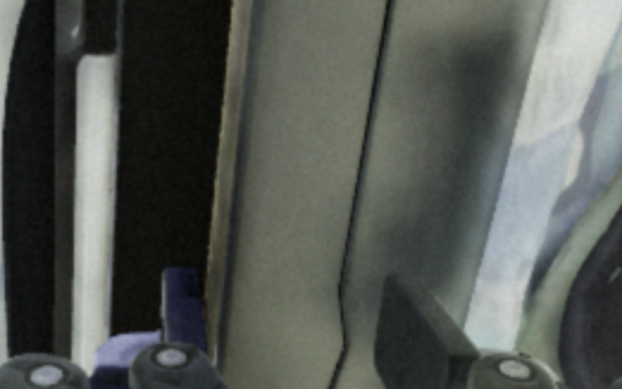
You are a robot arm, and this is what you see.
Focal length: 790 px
Range to the green cloth at 535,328?
A. 83.0 centimetres B. 43.8 centimetres
-> B
Which one is farther, camera-wise: the surface at 418,51 or the surface at 260,294?
A. the surface at 260,294 B. the surface at 418,51
-> B
Of the surface at 251,94 and the surface at 108,332, which is a longer way from the camera?
A. the surface at 251,94 B. the surface at 108,332
-> B
Depth-wise, the surface at 604,325 or the surface at 58,335: which comes first?
A. the surface at 58,335 B. the surface at 604,325
-> A
Estimate the camera's range to the surface at 41,25.
A. 8.8 centimetres B. 15.0 centimetres
-> B
